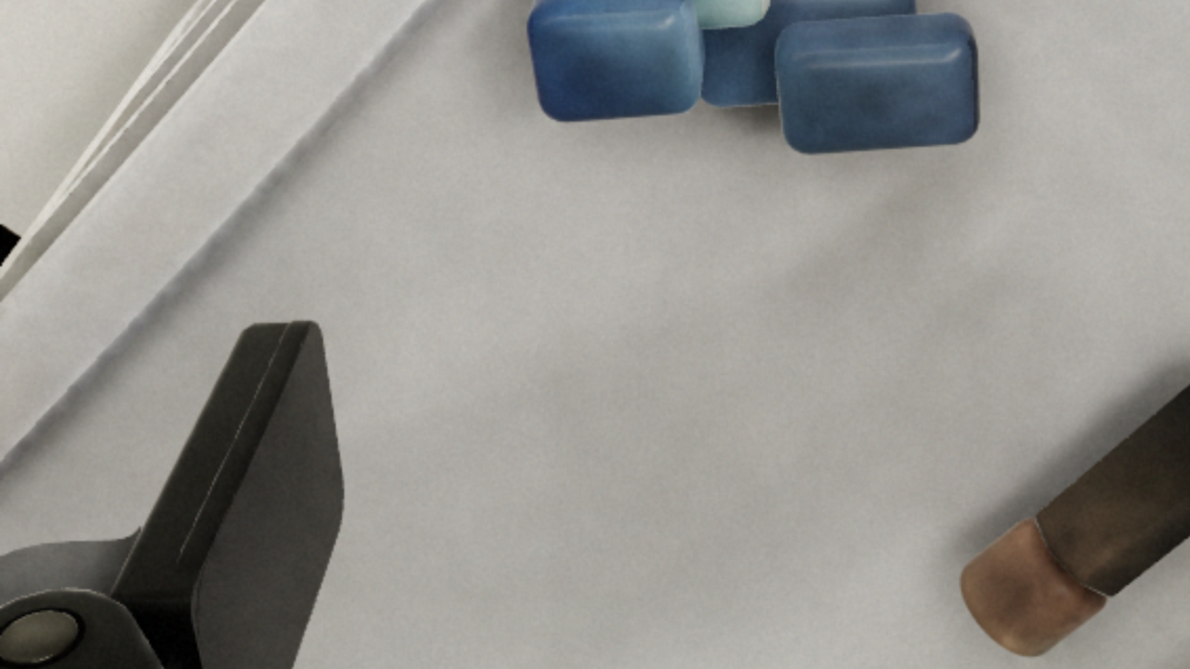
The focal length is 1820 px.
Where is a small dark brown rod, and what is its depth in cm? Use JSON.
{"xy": [1046, 579], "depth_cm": 23.8}
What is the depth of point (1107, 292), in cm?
23.7
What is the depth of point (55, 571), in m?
0.13
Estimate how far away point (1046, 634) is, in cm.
24.1
